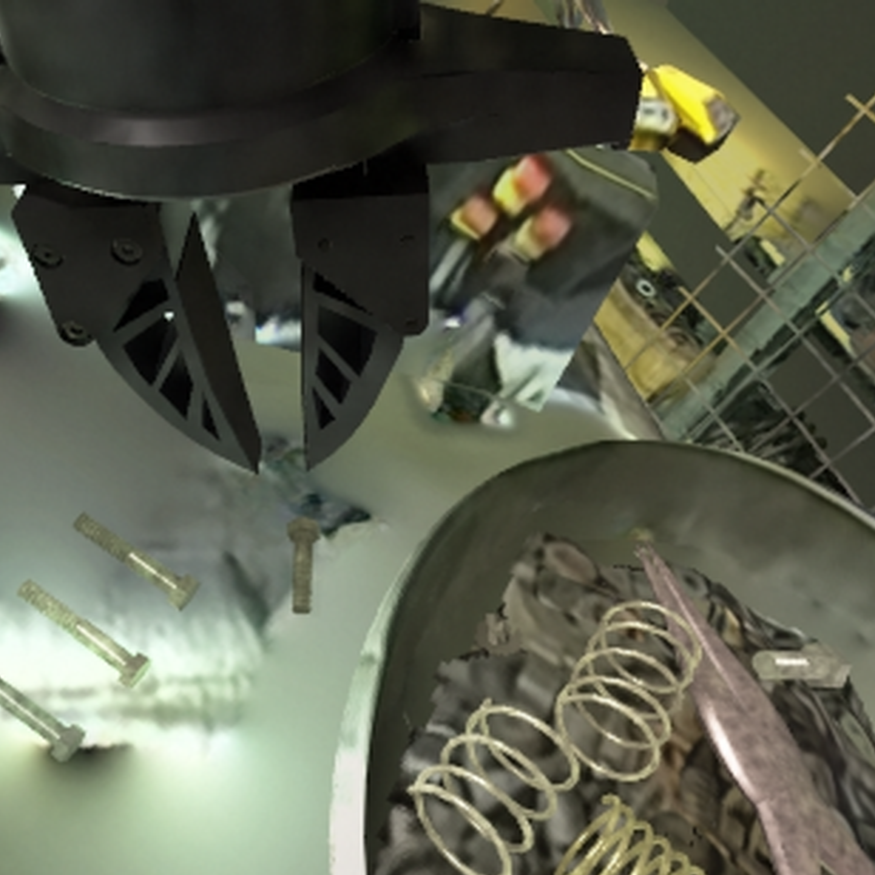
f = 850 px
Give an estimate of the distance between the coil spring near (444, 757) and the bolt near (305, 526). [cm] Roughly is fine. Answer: 9 cm
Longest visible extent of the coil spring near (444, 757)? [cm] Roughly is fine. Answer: 3 cm
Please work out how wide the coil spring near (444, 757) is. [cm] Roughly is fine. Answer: 2 cm
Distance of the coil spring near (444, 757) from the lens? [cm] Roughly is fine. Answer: 18 cm
